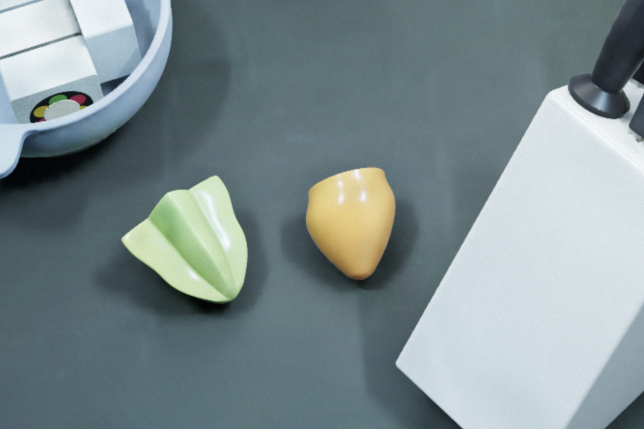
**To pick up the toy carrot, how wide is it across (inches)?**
1.4 in

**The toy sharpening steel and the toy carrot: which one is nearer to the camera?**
the toy sharpening steel

